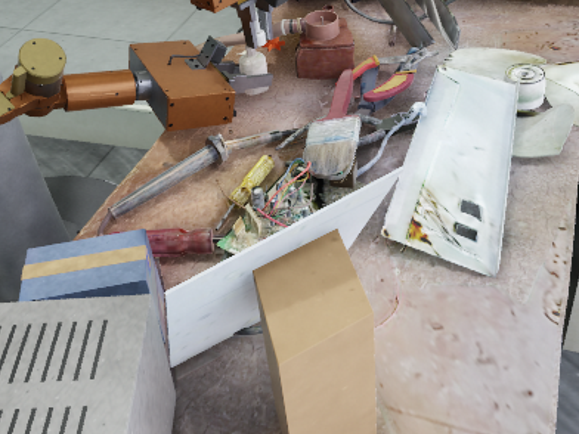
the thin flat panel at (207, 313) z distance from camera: 52 centimeters
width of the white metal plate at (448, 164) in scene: 11 centimeters
